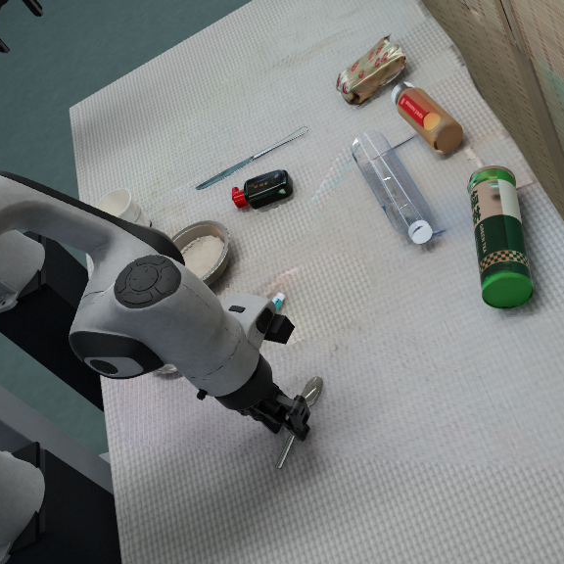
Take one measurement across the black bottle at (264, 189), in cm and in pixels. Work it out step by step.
True size ≈ 8.5 cm
Edge pixels: (243, 197), (292, 179)
Size in the image = √((292 − 243)² + (197 − 179)²) = 52 px
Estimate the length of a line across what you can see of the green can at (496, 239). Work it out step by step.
True size ≈ 6.3 cm
Edge pixels: (475, 242), (523, 236)
Size in the image = √((523 − 475)² + (242 − 236)²) = 48 px
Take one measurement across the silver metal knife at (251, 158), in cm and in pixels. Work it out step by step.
True size ≈ 22.1 cm
Edge pixels: (196, 189), (307, 128)
Size in the image = √((307 − 196)² + (189 − 128)²) = 127 px
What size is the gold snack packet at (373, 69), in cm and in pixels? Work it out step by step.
True size ≈ 12.5 cm
Edge pixels: (340, 92), (402, 50)
Size in the image = √((402 − 340)² + (92 − 50)²) = 75 px
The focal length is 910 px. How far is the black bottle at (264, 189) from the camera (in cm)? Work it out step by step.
Depth = focal length × true size / size in the image = 910 × 8.5 / 52 = 148.8 cm
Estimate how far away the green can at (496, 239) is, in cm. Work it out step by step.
Depth = focal length × true size / size in the image = 910 × 6.3 / 48 = 119.4 cm
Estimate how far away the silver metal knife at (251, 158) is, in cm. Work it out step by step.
Depth = focal length × true size / size in the image = 910 × 22.1 / 127 = 158.4 cm
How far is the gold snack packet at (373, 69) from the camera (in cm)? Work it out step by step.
Depth = focal length × true size / size in the image = 910 × 12.5 / 75 = 151.7 cm
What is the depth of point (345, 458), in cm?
114.8
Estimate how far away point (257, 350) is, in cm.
105.6
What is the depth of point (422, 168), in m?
1.398
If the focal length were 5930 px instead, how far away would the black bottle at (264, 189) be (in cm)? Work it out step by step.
Depth = focal length × true size / size in the image = 5930 × 8.5 / 52 = 969.3 cm
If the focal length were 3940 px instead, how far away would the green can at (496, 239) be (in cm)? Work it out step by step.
Depth = focal length × true size / size in the image = 3940 × 6.3 / 48 = 517.1 cm
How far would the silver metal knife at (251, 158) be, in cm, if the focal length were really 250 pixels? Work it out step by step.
Depth = focal length × true size / size in the image = 250 × 22.1 / 127 = 43.5 cm
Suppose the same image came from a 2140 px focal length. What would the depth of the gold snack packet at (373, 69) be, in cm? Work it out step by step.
Depth = focal length × true size / size in the image = 2140 × 12.5 / 75 = 356.7 cm
